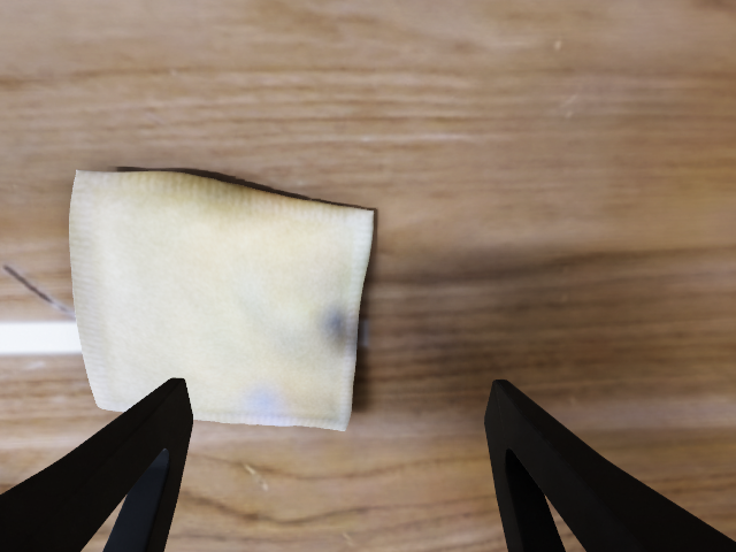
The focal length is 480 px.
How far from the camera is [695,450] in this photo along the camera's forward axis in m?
0.195

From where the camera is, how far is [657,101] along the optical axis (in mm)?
183

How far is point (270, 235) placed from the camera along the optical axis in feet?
0.556

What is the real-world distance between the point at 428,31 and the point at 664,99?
9.4 centimetres

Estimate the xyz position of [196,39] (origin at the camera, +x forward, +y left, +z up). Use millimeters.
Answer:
(174, 63, 86)

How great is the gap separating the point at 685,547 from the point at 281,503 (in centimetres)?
16.3

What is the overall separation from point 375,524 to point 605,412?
4.08 inches

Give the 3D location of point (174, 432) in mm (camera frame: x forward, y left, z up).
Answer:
(99, 40, -32)

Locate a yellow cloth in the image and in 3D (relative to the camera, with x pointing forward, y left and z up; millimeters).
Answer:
(213, 289), at (165, 54, -5)

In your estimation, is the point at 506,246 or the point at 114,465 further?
the point at 506,246

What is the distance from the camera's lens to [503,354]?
189mm

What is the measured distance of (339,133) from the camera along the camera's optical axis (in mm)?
179

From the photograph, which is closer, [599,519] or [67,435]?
[599,519]

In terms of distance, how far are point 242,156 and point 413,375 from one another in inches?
4.20

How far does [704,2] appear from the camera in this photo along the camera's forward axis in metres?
0.180

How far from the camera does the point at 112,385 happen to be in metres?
0.161

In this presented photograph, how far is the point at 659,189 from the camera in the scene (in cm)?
18.6
